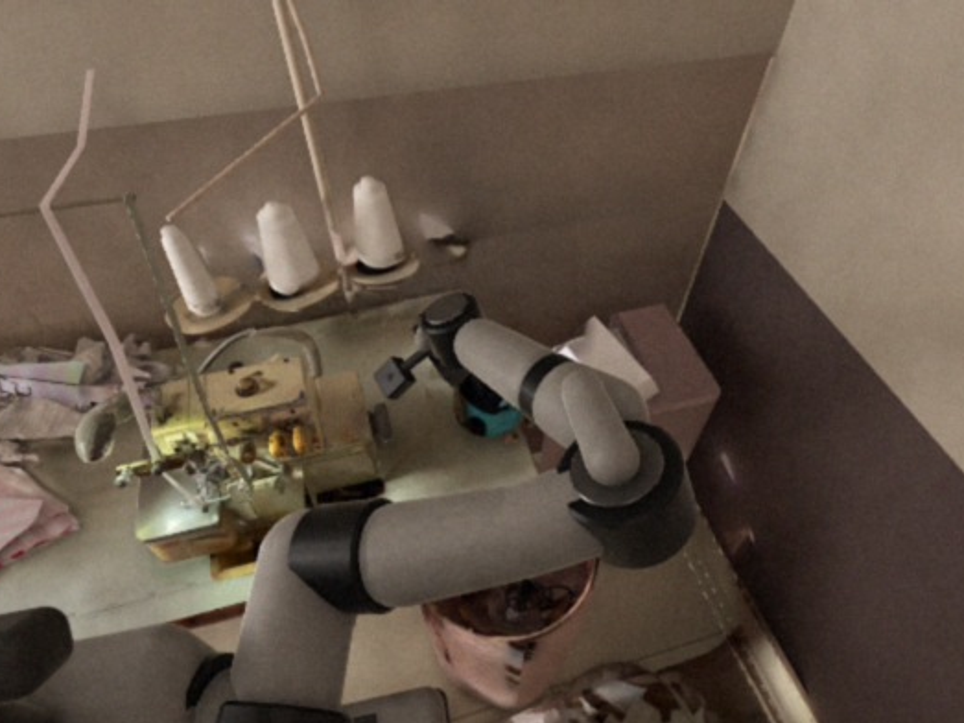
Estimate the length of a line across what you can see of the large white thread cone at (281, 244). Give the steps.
True span ≈ 14.7 cm
Opposite edges: (265, 206), (303, 295)
Span in pixels = sqrt((303 - 265)^2 + (295 - 206)^2) = 97 px
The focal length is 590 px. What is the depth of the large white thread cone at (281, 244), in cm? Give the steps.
Distance from the camera = focal length * true span / span in pixels = 590 * 14.7 / 97 = 89.4 cm
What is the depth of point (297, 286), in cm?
95.4
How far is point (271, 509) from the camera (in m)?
0.841
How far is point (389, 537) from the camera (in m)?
0.424
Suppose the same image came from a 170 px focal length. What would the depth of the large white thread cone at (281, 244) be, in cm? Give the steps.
Distance from the camera = focal length * true span / span in pixels = 170 * 14.7 / 97 = 25.8 cm
